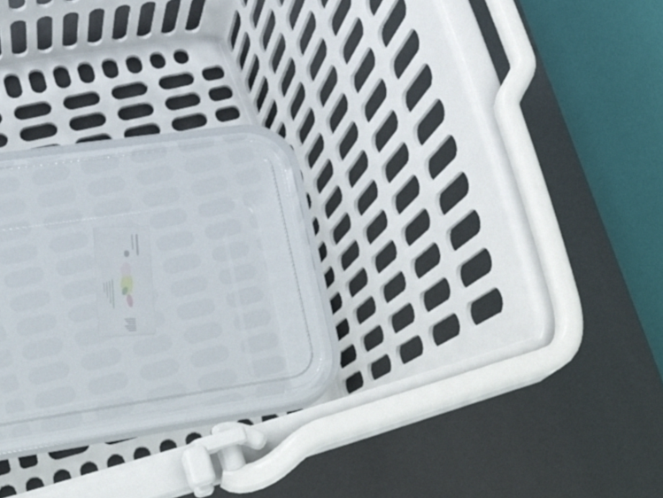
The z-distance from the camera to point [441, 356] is 532 mm.
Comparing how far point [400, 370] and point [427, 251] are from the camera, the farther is point [427, 251].
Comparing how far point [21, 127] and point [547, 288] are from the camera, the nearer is point [547, 288].
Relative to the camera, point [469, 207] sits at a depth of 490 mm.
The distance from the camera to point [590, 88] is 963 mm.
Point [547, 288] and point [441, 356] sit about 92 mm from each other.
